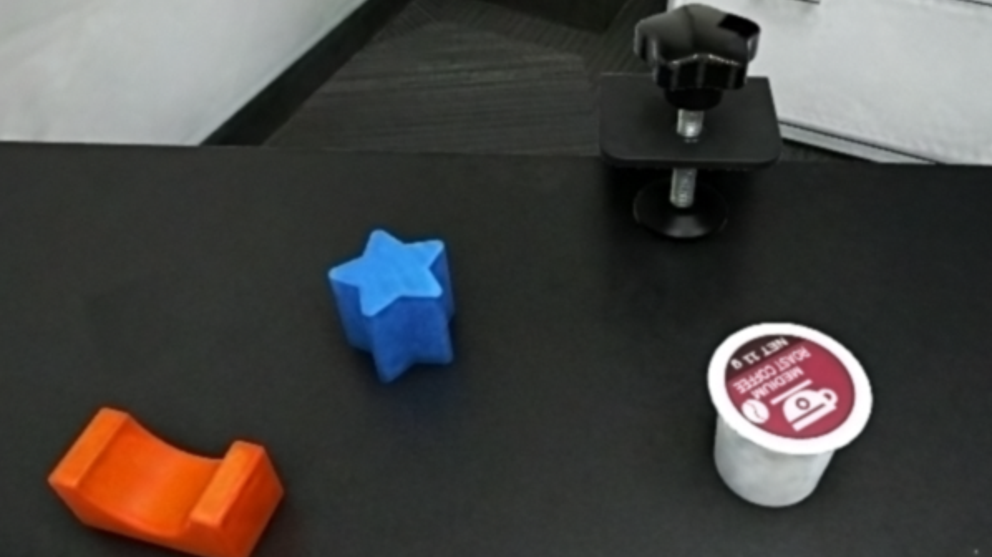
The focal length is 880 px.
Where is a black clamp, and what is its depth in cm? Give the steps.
Location: (697, 125)
Edges: (664, 13), (707, 238)
Span in pixels = sqrt((707 - 664)**2 + (238 - 13)**2) = 229 px
True span ~ 9.9 cm
Depth = focal length * true span / span in pixels = 880 * 9.9 / 229 = 38.0 cm
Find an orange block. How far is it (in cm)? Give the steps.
Location: (138, 491)
Edges: (66, 455), (273, 513)
Span in pixels = sqrt((273 - 66)**2 + (513 - 455)**2) = 215 px
True span ~ 6.6 cm
Depth = focal length * true span / span in pixels = 880 * 6.6 / 215 = 27.0 cm
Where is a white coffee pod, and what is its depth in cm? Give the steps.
Location: (785, 411)
Edges: (789, 323), (789, 503)
Span in pixels = 503 - 323 = 180 px
True span ~ 6.0 cm
Depth = focal length * true span / span in pixels = 880 * 6.0 / 180 = 29.3 cm
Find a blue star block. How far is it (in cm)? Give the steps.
Location: (389, 300)
Edges: (377, 230), (417, 362)
Span in pixels = sqrt((417 - 377)**2 + (362 - 230)**2) = 138 px
True span ~ 5.3 cm
Depth = focal length * true span / span in pixels = 880 * 5.3 / 138 = 33.8 cm
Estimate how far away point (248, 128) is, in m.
1.704
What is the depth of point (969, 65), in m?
1.519
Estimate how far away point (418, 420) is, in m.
0.323
